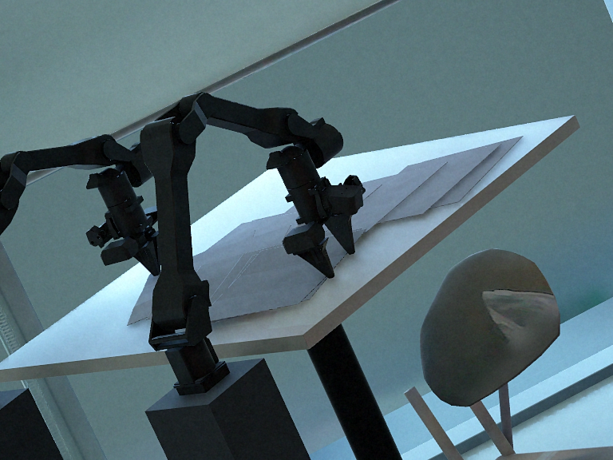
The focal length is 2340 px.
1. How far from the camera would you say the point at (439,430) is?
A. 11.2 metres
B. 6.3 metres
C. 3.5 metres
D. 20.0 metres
C. 3.5 metres
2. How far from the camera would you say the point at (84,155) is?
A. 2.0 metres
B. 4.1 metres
B. 4.1 metres
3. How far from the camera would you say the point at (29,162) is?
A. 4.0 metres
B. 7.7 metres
A. 4.0 metres
